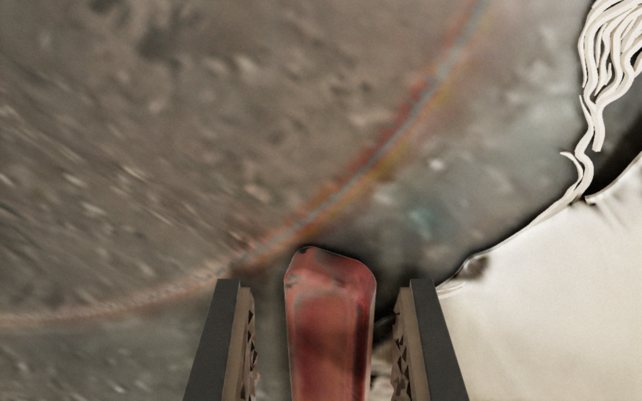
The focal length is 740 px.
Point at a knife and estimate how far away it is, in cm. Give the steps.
Position in the image: (339, 369)
Endpoints: (286, 323), (373, 323)
Span in pixels = 373 - 286 = 87 px
Real span ~ 1.6 cm
Depth = focal length * real span / span in pixels = 740 * 1.6 / 87 = 13.6 cm
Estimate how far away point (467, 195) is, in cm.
13.4
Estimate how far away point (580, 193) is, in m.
0.129
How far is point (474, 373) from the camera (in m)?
0.145
